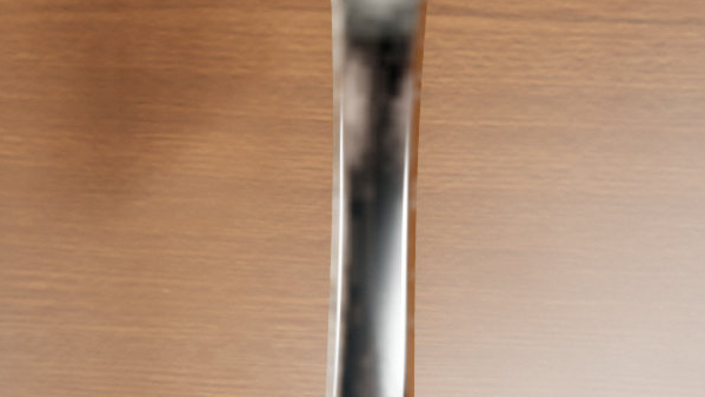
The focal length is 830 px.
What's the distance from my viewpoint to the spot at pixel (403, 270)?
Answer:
77 millimetres
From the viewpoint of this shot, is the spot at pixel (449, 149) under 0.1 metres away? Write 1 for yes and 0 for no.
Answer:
0
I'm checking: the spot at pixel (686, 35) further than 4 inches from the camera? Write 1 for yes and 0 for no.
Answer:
1
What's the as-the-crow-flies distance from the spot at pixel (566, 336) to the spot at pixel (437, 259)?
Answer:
36 millimetres
